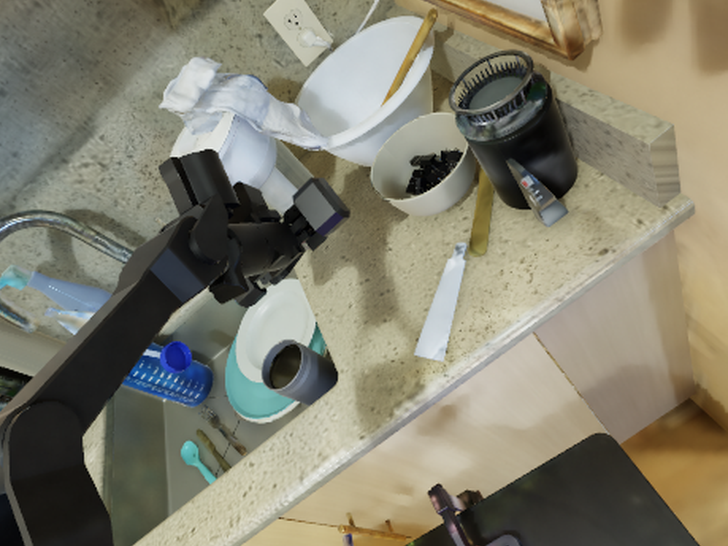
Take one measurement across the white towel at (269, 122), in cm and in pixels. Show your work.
Real size ≈ 24.2 cm
Endpoints: (169, 83), (326, 145)
Apparent size = √((326 - 169)² + (145 - 83)²) = 169 px
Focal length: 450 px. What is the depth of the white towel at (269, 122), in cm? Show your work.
Distance = focal length · real size / apparent size = 450 · 24.2 / 169 = 64.4 cm
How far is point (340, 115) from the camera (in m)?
0.887
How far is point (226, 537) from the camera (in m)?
0.601
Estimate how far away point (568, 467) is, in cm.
48.1
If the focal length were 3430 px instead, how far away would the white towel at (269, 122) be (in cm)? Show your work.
Distance = focal length · real size / apparent size = 3430 · 24.2 / 169 = 491.2 cm
